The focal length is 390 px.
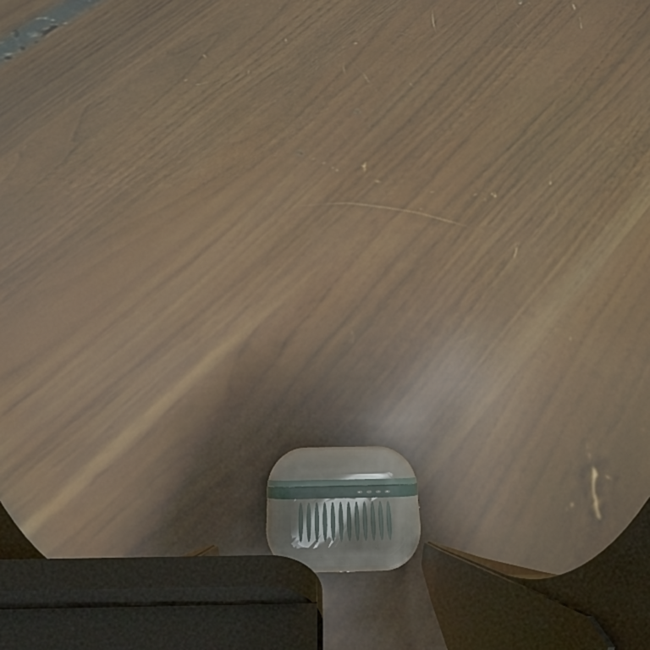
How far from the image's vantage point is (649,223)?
0.698 feet

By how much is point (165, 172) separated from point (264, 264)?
3.22 inches

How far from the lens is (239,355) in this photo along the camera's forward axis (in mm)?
188

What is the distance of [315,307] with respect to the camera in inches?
7.73

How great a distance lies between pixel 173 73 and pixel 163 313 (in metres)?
0.159

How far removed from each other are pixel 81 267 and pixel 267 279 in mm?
96

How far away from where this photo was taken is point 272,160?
8.82 inches

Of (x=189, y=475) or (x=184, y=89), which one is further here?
(x=184, y=89)

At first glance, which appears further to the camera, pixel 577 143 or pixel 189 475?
pixel 577 143

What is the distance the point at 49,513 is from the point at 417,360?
0.174 metres

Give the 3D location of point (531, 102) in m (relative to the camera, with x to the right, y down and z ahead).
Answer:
(0.126, -0.135, 0.239)

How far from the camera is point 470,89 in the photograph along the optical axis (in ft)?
0.793

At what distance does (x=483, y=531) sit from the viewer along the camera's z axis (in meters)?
0.166

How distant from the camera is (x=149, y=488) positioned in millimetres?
170

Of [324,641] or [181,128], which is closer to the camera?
[324,641]

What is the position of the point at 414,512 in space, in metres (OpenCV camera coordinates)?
(0.034, 0.072, 0.150)

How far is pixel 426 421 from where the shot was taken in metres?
0.180

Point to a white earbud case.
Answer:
(376,509)
